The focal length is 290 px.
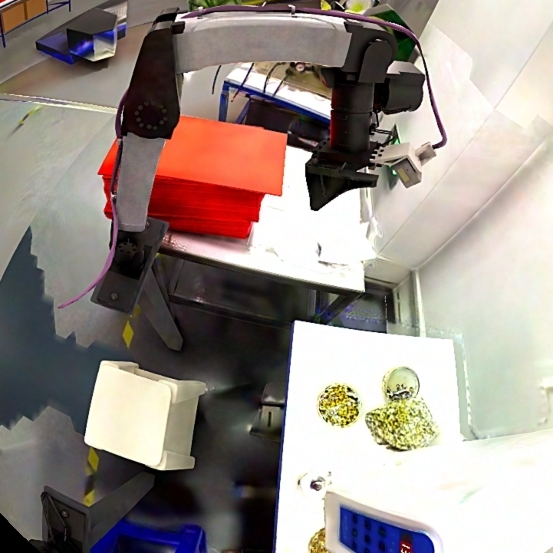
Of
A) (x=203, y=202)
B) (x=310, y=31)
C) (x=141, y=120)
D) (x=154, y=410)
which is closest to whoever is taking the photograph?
(x=310, y=31)

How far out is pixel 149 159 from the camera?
1.071 feet

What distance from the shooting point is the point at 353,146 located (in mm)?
345

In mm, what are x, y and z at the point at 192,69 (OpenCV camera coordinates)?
(-90, -195, 226)

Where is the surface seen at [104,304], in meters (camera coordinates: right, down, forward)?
(-0.340, 0.067, 0.512)

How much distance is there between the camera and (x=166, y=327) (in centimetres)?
90.9

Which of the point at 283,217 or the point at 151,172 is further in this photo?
the point at 283,217

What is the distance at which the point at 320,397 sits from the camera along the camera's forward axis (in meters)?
0.51

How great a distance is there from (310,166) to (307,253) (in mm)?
391

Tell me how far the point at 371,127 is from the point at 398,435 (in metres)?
0.53

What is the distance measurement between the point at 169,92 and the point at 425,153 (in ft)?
1.09

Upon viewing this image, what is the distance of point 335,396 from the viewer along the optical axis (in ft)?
1.68

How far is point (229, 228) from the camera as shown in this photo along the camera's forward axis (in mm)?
707

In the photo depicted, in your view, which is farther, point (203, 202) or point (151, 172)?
point (203, 202)

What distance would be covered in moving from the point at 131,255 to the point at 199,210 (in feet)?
0.71

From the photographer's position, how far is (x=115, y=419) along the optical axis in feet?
2.21

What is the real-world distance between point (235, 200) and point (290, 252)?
20.0cm

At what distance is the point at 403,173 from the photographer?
335 mm

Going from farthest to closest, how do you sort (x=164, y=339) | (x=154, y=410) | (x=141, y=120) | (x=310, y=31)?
(x=164, y=339) > (x=154, y=410) > (x=141, y=120) > (x=310, y=31)

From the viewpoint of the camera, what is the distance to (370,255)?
756 millimetres

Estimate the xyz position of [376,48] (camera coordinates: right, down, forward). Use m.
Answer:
(0.100, -0.238, 0.226)

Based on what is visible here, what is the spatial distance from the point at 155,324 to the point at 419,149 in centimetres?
86.6

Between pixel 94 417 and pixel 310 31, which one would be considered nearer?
pixel 310 31
